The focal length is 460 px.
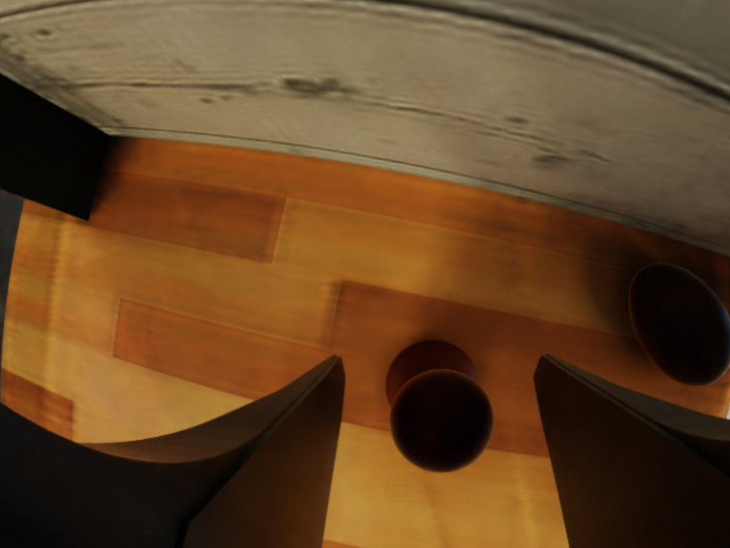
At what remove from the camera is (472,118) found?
0.393 feet

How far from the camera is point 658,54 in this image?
2.53 inches

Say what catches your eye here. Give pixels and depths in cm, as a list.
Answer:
- reddish-brown game pawn (418, 396): 12.1 cm
- dark brown egg (666, 292): 14.8 cm

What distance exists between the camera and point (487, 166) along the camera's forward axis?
158 mm

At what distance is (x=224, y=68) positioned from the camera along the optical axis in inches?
4.59

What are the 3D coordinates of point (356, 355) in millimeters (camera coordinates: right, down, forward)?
(-4, 34, 191)

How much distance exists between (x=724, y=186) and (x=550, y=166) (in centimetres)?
5.8

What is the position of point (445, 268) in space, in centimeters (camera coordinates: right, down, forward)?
(3.4, -0.2, 18.9)

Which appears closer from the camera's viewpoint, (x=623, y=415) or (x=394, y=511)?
(x=623, y=415)

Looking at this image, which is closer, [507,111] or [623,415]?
[623,415]

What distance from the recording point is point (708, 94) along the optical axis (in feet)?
0.226

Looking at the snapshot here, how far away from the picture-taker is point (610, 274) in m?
0.182

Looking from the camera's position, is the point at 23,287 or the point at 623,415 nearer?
the point at 623,415

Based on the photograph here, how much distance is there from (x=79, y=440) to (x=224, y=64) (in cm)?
20.3

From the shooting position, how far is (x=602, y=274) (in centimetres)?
18.2

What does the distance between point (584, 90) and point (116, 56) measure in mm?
127

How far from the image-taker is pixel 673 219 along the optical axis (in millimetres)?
153

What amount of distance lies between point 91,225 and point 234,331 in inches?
3.82
